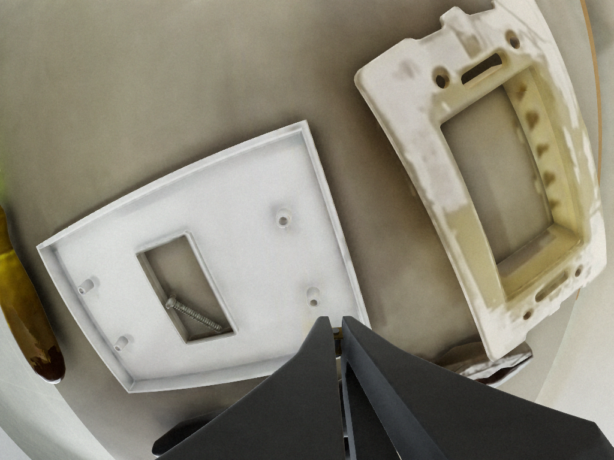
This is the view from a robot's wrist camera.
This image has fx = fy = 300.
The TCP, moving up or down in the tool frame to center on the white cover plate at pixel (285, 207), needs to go 3.6 centimeters up.
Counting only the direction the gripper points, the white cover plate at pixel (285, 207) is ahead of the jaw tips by 1.7 centimeters.
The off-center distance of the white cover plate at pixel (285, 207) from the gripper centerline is 1.5 centimeters left.
